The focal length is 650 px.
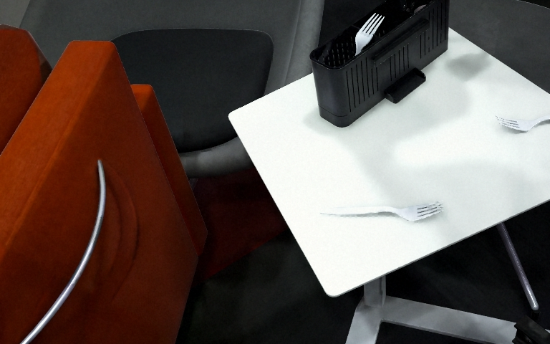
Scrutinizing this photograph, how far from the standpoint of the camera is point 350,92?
94.1 centimetres

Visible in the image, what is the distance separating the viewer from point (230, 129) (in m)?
1.346

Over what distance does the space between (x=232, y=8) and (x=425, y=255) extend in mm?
1070

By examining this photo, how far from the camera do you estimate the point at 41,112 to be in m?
0.940

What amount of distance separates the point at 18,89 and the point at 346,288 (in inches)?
22.31

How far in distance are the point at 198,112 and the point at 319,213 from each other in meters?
0.617

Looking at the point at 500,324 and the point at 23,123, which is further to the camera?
the point at 500,324

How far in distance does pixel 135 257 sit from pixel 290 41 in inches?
25.18

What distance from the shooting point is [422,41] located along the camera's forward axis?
1.006m

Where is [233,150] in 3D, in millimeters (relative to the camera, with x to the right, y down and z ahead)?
(-85, -45, 1329)

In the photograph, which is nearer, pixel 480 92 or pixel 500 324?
pixel 480 92

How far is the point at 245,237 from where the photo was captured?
5.673 ft

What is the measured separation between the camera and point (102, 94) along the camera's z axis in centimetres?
101.2

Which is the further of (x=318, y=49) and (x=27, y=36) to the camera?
(x=27, y=36)

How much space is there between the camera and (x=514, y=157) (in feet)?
2.920

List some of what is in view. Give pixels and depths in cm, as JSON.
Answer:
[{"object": "fork", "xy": [407, 211], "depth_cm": 85.0}]

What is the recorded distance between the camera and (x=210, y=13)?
1.709 m

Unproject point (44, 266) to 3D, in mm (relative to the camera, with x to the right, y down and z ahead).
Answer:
(-304, 125, 858)
